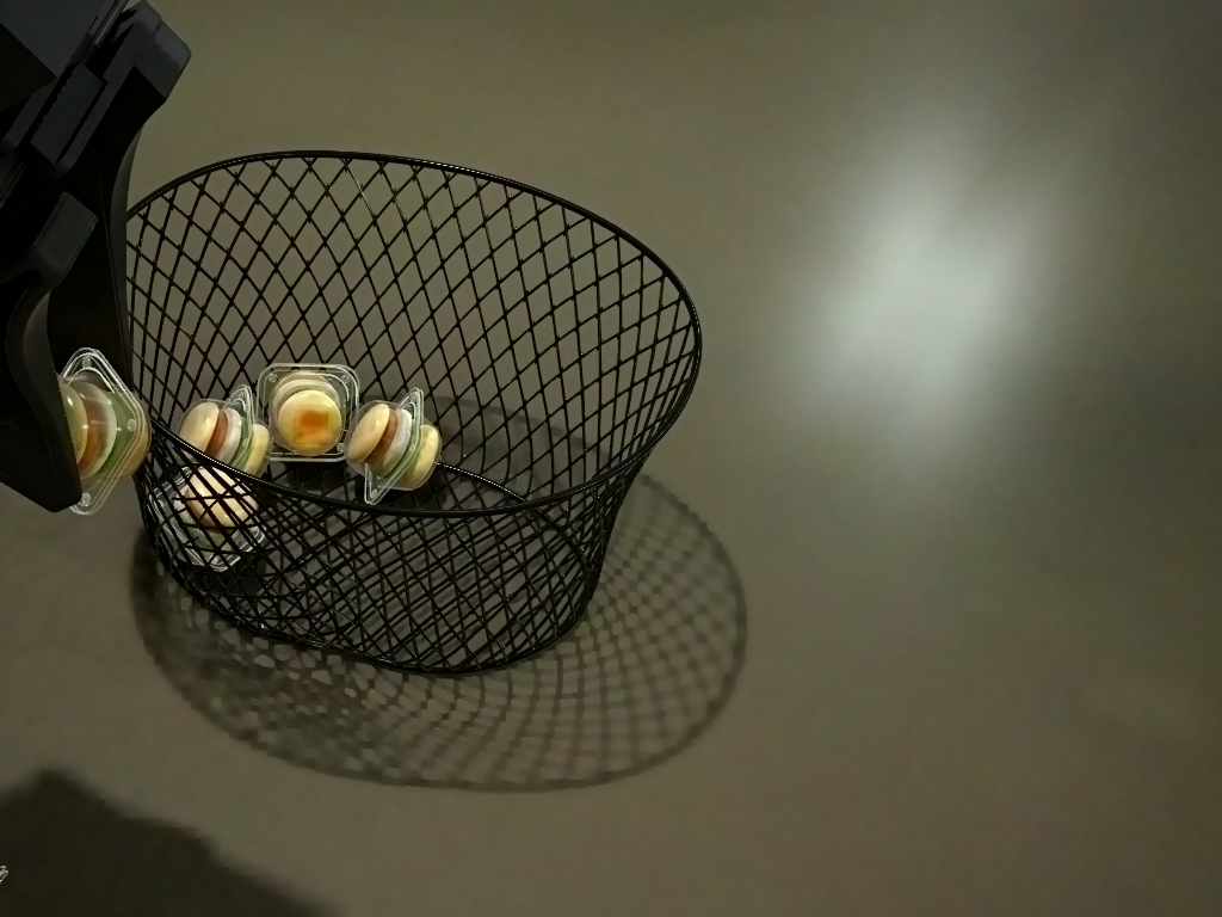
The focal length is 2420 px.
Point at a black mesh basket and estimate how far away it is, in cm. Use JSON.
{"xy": [204, 461], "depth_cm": 71.1}
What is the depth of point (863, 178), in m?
1.062
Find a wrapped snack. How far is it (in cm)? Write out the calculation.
Pixel: (402, 439)
Edges: (374, 400), (410, 490)
Span in the image = sqrt((410 - 374)^2 + (490 - 400)^2) = 97 px
Actual span ≈ 3.4 cm
Depth = focal length * actual span / span in the image = 2420 * 3.4 / 97 = 84.8 cm
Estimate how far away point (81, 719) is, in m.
0.767
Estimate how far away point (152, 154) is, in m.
0.997
